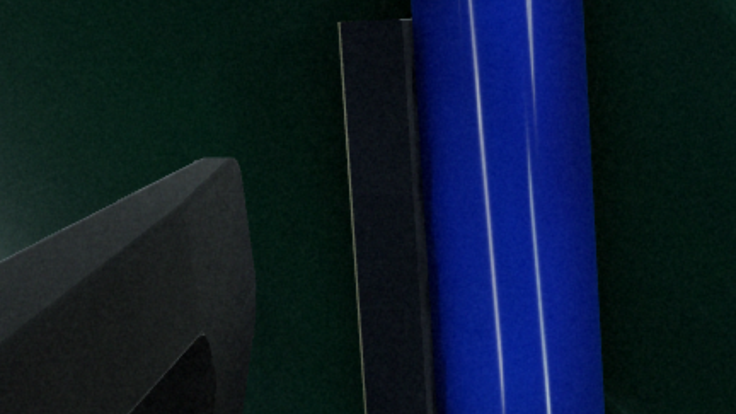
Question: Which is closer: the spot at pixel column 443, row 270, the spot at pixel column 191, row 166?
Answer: the spot at pixel column 191, row 166

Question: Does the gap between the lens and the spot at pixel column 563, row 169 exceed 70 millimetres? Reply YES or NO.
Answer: YES

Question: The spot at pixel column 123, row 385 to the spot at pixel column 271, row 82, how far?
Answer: 84 millimetres

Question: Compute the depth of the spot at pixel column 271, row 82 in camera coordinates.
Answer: 164 millimetres

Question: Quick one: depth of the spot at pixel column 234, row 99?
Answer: 164 millimetres

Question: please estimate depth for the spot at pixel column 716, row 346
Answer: 163 millimetres

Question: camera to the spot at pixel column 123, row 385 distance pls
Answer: 83 millimetres

